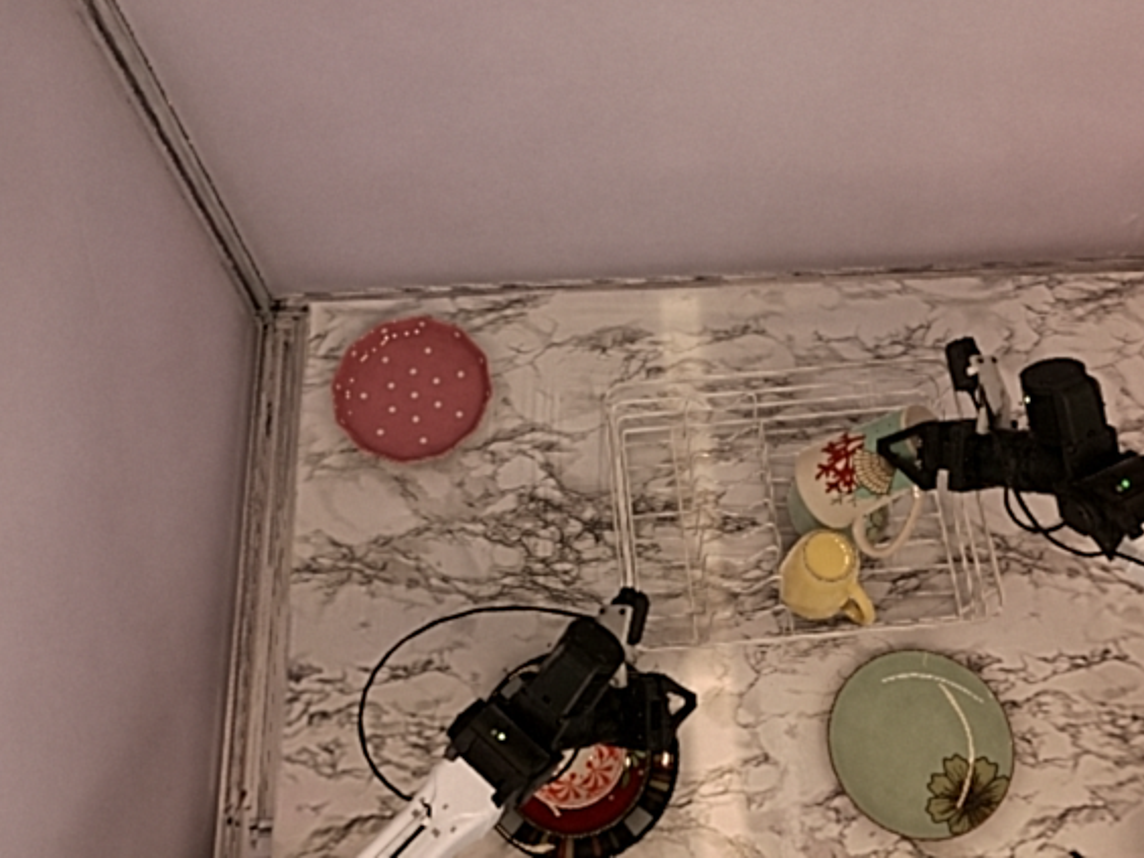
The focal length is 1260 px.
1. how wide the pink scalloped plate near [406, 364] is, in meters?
0.19 metres
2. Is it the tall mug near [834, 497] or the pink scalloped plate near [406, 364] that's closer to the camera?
the tall mug
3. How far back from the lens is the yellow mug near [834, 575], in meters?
1.32 metres
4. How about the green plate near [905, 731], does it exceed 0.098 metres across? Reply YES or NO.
YES
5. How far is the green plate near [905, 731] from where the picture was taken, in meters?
1.37 metres
